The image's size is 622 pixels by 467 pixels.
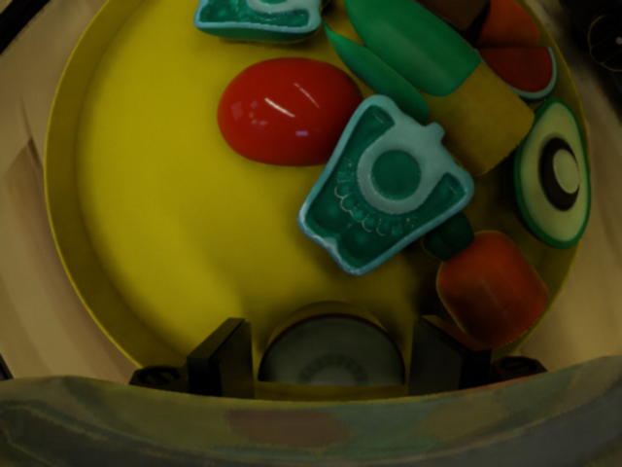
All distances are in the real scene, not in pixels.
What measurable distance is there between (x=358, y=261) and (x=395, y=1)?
0.091m

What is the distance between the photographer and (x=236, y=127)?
0.342 ft

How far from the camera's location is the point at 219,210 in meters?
0.118

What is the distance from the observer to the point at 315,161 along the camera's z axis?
11.4 cm

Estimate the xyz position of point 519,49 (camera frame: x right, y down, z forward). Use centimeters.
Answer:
(9.0, -7.9, 9.7)

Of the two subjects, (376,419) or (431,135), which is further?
(431,135)

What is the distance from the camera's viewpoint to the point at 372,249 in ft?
0.341

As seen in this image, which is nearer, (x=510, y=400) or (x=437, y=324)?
(x=510, y=400)

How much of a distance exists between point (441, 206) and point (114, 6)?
0.177 m

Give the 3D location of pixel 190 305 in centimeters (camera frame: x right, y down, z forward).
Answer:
(-4.9, 2.9, 11.7)

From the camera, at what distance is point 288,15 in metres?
0.102

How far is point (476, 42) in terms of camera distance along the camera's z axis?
10.0 centimetres

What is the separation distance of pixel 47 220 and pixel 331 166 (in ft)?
0.483

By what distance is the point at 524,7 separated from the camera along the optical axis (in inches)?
4.06

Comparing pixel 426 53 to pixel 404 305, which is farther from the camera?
pixel 404 305

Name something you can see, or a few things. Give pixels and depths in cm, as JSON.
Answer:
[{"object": "red toy tomato", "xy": [311, 112], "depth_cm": 9.7}, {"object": "teal toy", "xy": [351, 211], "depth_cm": 10.3}, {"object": "orange toy carrot", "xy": [498, 274], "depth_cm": 8.4}, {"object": "half-round toy food", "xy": [362, 341], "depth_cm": 9.5}, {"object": "green avocado", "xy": [536, 195], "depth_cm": 9.1}]

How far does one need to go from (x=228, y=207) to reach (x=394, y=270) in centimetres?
6.9

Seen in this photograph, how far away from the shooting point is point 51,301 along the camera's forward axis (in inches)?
4.76
